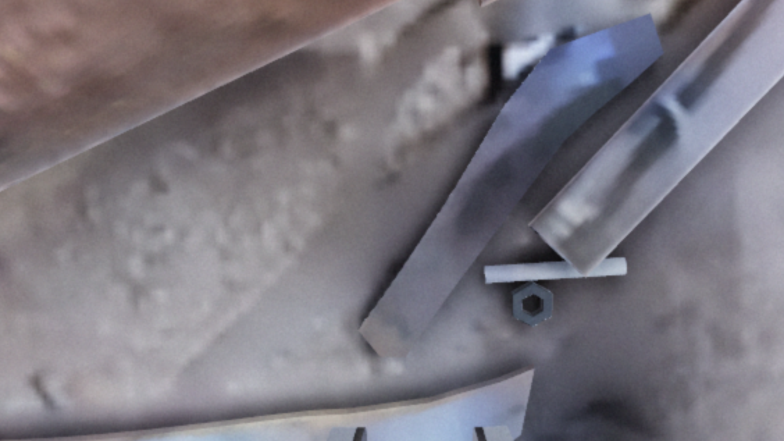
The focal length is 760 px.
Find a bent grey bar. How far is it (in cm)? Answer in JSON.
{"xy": [487, 178], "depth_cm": 26.7}
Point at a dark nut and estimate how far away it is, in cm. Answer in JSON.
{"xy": [545, 298], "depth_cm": 27.0}
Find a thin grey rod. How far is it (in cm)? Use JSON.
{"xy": [531, 273], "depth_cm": 26.9}
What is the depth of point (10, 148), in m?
0.18
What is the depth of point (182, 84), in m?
0.19
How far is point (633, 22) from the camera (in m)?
0.26
